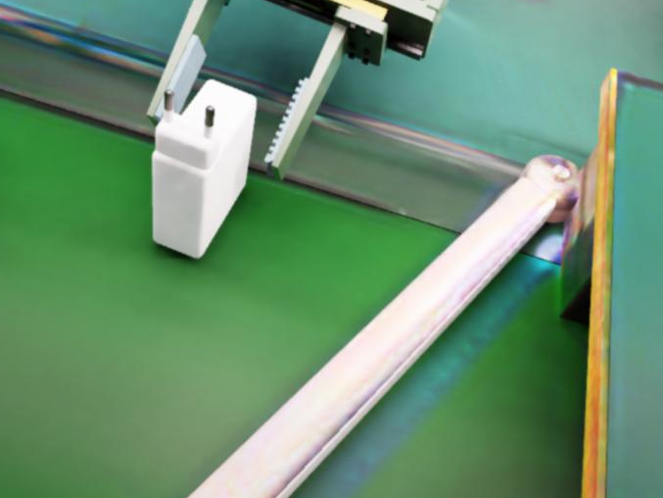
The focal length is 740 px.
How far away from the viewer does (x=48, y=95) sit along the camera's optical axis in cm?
41.4

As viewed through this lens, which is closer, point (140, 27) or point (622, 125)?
point (622, 125)

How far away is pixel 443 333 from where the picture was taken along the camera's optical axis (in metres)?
0.368

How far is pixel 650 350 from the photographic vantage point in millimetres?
285

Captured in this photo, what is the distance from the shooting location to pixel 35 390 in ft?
1.023

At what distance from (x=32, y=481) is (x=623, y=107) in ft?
1.053

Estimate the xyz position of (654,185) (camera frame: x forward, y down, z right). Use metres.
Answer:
(0.341, -0.029, 0.151)

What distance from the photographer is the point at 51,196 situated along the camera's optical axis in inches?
14.74

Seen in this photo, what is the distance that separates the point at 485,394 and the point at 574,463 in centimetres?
5.1

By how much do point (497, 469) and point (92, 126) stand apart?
0.904 ft

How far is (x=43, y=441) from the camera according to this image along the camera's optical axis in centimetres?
30.0

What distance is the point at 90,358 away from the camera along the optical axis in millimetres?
325

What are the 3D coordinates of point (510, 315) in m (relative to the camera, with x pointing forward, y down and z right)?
(0.383, 0.035, 0.094)

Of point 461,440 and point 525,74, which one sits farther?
point 525,74

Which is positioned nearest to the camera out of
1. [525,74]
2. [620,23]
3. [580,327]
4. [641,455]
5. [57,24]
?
[641,455]

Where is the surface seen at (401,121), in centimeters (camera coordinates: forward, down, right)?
(45.9, -7.9, 4.3)

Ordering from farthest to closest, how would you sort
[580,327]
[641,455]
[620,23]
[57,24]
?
[620,23]
[57,24]
[580,327]
[641,455]

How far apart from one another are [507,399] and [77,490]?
0.196 metres

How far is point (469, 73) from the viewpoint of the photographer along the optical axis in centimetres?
50.2

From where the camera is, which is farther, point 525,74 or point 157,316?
point 525,74

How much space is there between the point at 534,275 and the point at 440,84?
15.5cm

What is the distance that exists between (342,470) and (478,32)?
34.7cm

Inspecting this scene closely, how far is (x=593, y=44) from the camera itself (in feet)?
1.816
